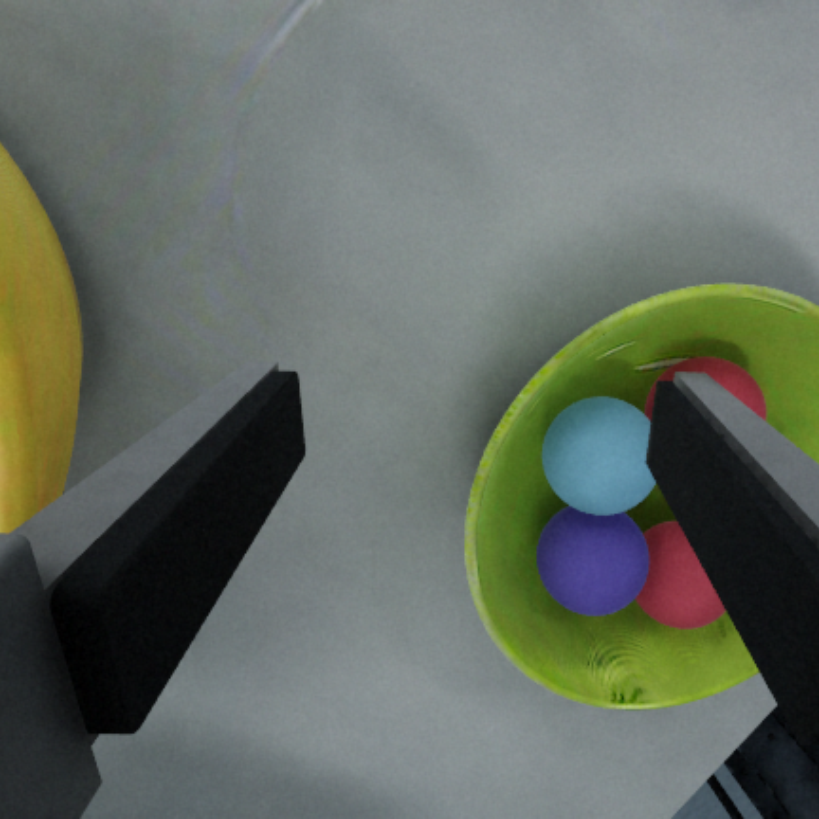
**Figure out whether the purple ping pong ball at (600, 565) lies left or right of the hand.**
Right.

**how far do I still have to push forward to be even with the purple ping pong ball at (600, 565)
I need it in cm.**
Around 8.8cm.

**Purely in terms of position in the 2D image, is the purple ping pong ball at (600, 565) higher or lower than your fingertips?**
Lower.

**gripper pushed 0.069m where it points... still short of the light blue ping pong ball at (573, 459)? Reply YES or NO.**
YES.

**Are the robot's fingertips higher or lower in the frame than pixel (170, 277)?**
Lower.

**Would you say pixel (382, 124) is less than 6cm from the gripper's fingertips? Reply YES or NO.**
NO.

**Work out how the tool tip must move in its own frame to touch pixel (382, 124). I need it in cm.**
Left by 2.9cm, up by 4.2cm, forward by 12.3cm.

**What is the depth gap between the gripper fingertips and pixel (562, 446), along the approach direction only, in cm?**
Around 9.8cm.

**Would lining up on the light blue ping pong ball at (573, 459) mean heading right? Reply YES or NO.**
YES.

